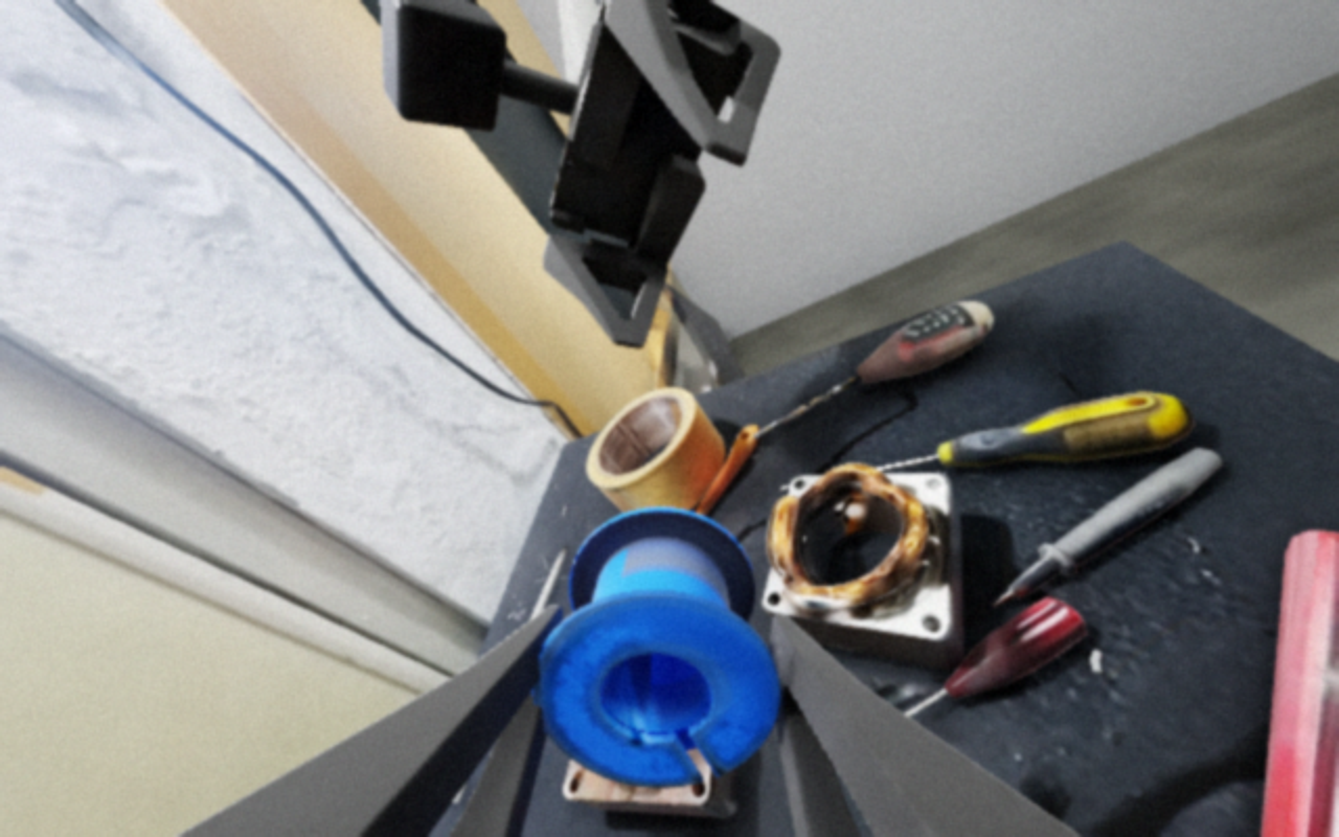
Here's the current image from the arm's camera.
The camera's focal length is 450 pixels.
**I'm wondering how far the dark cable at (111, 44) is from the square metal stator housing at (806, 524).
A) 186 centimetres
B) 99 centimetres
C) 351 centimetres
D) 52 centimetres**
D)

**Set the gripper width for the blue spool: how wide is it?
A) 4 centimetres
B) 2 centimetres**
A)

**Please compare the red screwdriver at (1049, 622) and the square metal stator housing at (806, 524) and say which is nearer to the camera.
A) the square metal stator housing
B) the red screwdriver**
B)

